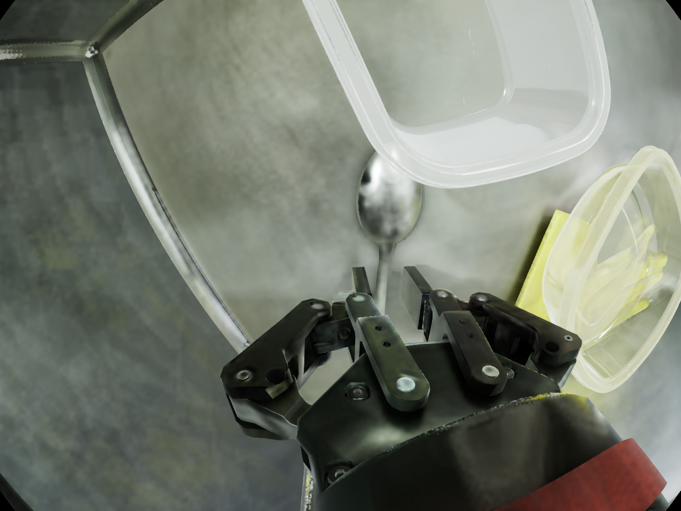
Out of the surface at 316,246 and the clear plastic container at 543,50, closest to the camera is the clear plastic container at 543,50.
The camera's distance to the surface at 215,94 comes out to 130mm.
The distance from the camera to the surface at 128,306 is 123mm.
The direct distance between the surface at 432,501 and the clear plastic container at 543,50 works out to 165mm.
In camera coordinates, the surface at 432,501 has a depth of 27mm.
The camera is separated from the surface at 471,319 by 98mm.
In camera coordinates, the surface at 586,182 has a depth of 151mm.
